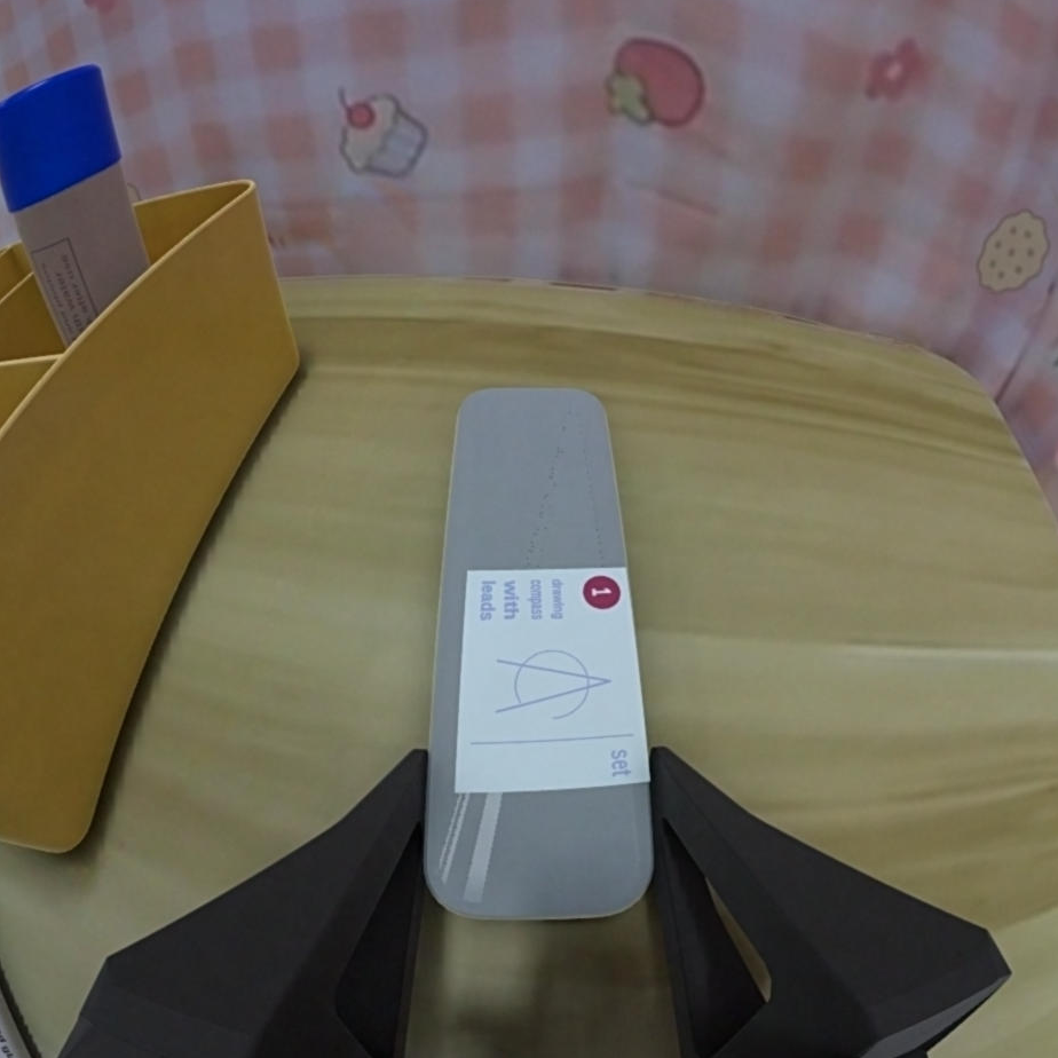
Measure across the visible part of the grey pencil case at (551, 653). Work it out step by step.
Real size ≈ 4.2 cm
Edge pixels: (435, 653), (637, 653)
Size in the image = 637 - 435 = 202 px
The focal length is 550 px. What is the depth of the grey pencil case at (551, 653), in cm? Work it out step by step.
Depth = focal length × real size / size in the image = 550 × 4.2 / 202 = 11.4 cm
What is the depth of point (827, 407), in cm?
19.9
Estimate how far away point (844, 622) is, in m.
0.141
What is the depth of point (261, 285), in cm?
16.5
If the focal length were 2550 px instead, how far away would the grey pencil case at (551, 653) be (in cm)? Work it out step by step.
Depth = focal length × real size / size in the image = 2550 × 4.2 / 202 = 53.0 cm
